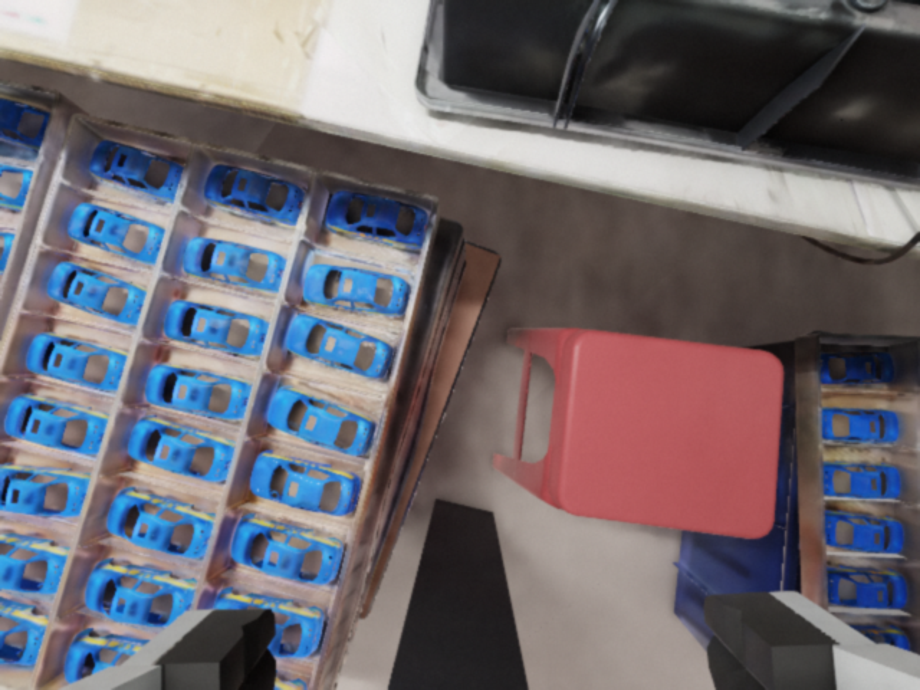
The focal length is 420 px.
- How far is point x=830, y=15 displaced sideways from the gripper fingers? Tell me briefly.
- Should be 171mm to the right.
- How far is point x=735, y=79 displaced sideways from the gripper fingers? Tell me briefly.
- Should be 151mm to the right.
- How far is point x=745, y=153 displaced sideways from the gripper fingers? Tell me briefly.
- Should be 182mm to the right.
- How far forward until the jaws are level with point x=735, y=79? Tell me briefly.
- Approx. 153mm.
